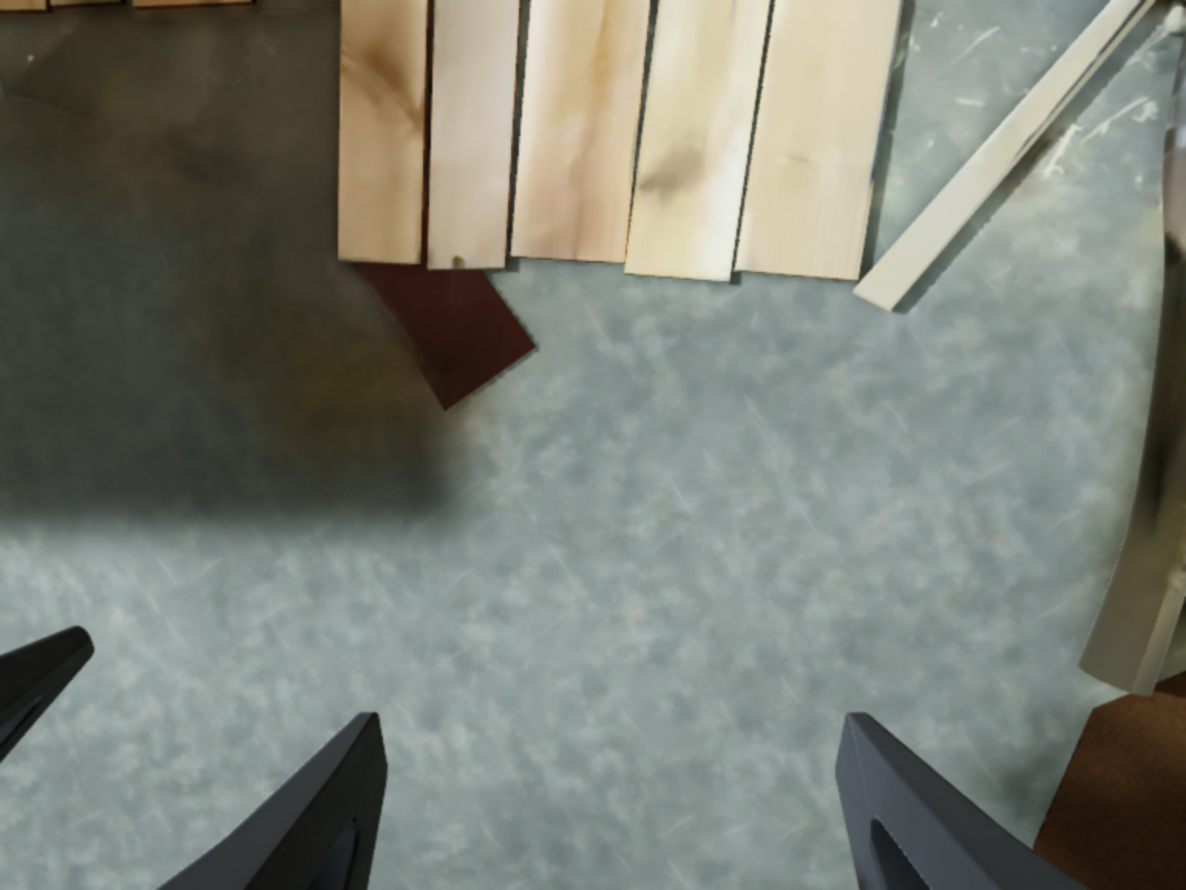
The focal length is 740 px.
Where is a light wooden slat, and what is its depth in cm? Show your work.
Location: (397, 73)
Edges: (339, 130), (427, 133)
Span in pixels = sqrt((427 - 339)^2 + (133 - 130)^2) = 88 px
Real span: about 5.5 cm
Depth = focal length * real span / span in pixels = 740 * 5.5 / 88 = 46.2 cm
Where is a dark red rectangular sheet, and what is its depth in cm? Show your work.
Location: (437, 303)
Edges: (397, 330), (481, 270)
Span in pixels = sqrt((481 - 397)^2 + (330 - 270)^2) = 103 px
Real span: about 6.5 cm
Depth = focal length * real span / span in pixels = 740 * 6.5 / 103 = 46.7 cm
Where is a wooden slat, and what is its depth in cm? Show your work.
Location: (464, 180)
Edges: (431, 133), (514, 136)
Span in pixels = sqrt((514 - 431)^2 + (136 - 133)^2) = 83 px
Real span: about 5.1 cm
Depth = focal length * real span / span in pixels = 740 * 5.1 / 83 = 45.5 cm
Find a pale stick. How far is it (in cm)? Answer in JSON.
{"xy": [975, 187], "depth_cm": 39.9}
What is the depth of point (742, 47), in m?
0.41
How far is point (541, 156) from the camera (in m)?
0.43
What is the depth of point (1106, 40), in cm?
38.3
